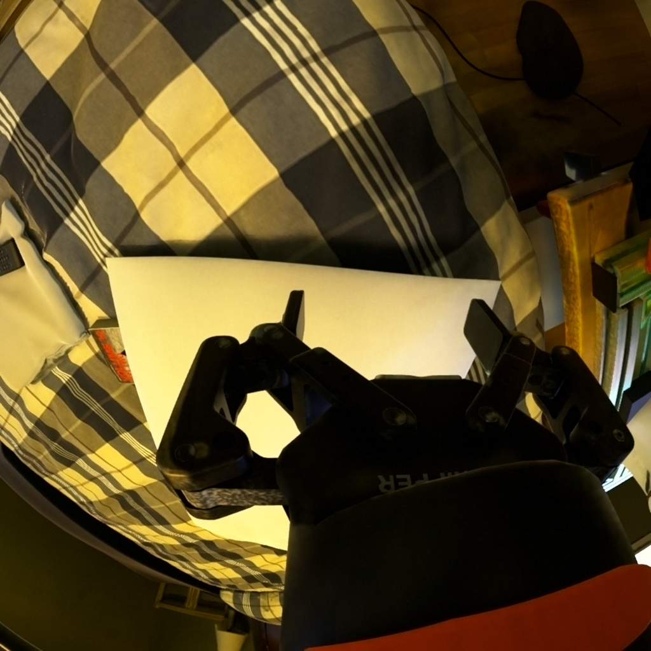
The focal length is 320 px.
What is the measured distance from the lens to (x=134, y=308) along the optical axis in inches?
12.01

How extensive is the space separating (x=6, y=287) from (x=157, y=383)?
388 mm

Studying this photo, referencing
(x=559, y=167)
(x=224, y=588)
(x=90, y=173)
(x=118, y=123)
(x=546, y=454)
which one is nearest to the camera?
(x=546, y=454)

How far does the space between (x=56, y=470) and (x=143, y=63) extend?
1073mm

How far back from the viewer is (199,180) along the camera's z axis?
28.1cm

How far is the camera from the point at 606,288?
20.4cm

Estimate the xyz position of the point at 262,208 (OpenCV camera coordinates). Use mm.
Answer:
(-60, -111, 284)

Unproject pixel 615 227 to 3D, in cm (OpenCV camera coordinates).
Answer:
(26.5, -8.9, 19.7)

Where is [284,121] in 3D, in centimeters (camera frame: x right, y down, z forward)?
(-3.6, -17.9, 24.0)

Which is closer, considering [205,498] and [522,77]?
[205,498]

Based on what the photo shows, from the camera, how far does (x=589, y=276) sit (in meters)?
0.225

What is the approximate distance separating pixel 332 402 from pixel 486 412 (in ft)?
0.134

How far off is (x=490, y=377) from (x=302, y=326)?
8.7 cm

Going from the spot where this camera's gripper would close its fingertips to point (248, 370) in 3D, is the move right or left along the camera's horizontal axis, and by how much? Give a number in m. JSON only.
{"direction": "left", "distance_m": 0.059}

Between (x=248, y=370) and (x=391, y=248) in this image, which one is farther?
(x=391, y=248)

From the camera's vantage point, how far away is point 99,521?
1.224 meters

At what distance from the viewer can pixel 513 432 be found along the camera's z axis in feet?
0.250

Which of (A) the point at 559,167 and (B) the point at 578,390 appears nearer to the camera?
(B) the point at 578,390

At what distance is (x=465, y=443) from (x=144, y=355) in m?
0.339

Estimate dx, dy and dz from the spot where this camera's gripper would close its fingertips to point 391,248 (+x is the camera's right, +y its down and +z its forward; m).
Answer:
(0.030, -0.059, 0.125)

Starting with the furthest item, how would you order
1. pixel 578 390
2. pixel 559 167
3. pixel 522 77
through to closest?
pixel 559 167, pixel 522 77, pixel 578 390

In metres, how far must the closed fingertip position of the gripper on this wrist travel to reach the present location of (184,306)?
0.206

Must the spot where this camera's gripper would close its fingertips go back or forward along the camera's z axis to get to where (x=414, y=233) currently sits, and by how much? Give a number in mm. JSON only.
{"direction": "forward", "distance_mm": 118}

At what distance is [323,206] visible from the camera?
0.287 m

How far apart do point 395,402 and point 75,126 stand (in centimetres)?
41.1

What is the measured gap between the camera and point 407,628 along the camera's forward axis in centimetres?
2.5

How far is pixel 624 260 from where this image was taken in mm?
185
